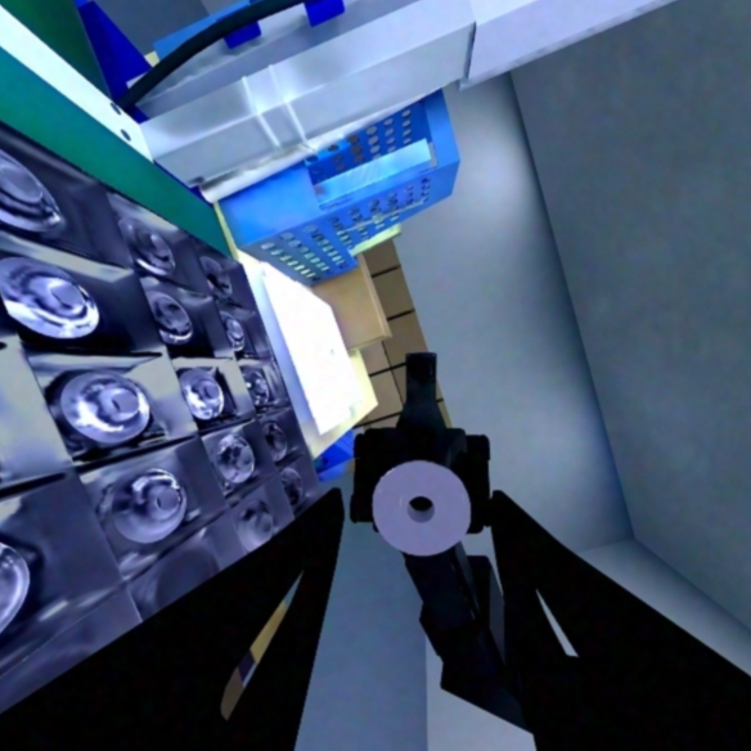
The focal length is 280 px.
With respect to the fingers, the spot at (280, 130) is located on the left.
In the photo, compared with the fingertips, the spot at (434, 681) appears lower.
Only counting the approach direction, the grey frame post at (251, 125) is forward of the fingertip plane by 286 millimetres.
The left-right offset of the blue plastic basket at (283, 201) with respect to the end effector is 180 millimetres to the left.
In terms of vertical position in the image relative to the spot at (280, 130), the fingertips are further down.
